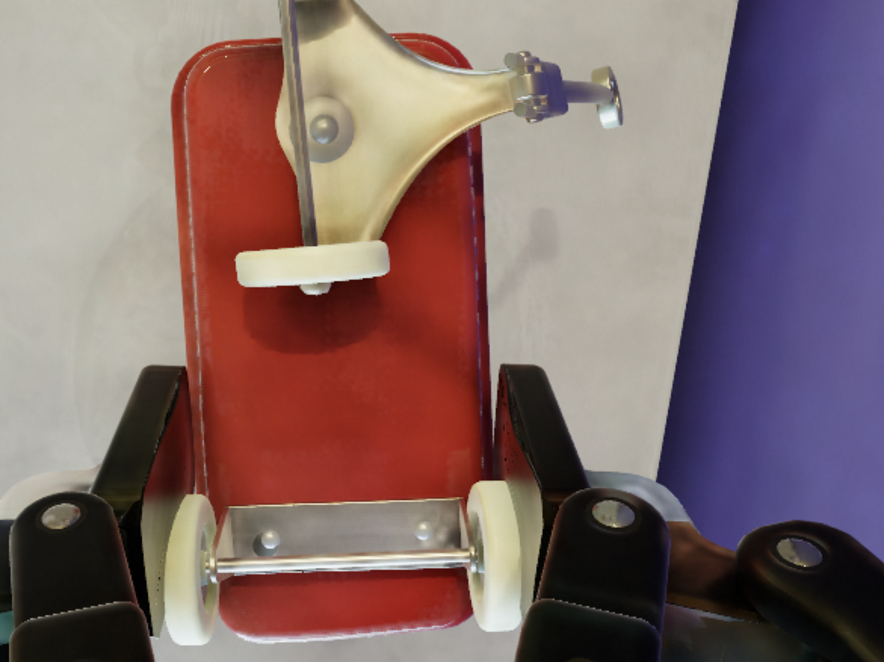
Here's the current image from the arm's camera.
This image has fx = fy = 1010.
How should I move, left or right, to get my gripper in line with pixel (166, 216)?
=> left
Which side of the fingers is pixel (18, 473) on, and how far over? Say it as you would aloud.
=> left by three inches
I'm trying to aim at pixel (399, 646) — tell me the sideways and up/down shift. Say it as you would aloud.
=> right by one inch; down by four inches
